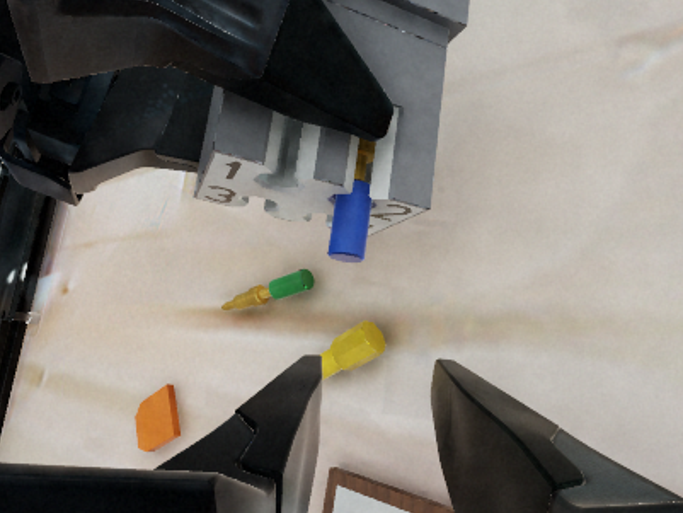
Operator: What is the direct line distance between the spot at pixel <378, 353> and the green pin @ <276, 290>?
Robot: around 6.0 cm
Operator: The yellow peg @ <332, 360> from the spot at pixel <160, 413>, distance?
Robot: around 12.1 cm
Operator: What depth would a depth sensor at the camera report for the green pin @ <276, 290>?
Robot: around 22.1 cm
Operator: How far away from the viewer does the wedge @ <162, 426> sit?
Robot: around 25.2 cm
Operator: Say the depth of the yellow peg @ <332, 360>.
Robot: around 19.0 cm
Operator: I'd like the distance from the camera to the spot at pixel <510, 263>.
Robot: around 17.0 cm
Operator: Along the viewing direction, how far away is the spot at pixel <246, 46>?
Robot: around 10.0 cm
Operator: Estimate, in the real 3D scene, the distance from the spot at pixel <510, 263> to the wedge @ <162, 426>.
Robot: around 19.1 cm
